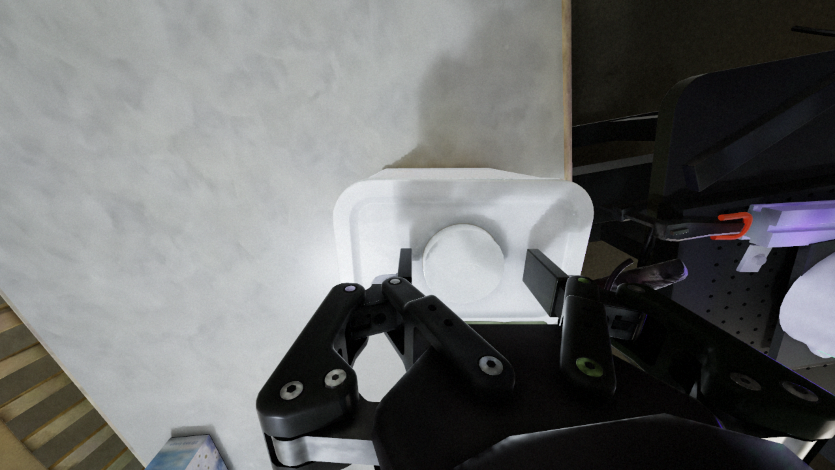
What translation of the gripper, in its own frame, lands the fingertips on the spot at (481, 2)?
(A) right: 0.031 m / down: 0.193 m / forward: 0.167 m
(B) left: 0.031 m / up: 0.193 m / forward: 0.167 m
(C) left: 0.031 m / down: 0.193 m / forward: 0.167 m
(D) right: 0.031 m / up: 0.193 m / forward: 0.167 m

D

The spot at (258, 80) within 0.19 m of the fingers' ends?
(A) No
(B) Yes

A

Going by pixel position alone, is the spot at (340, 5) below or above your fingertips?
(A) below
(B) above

B

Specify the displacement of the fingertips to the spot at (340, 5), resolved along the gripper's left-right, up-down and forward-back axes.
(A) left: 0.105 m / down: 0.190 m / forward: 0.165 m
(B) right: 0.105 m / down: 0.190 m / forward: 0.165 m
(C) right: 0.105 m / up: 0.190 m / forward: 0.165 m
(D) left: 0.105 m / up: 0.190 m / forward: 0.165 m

D

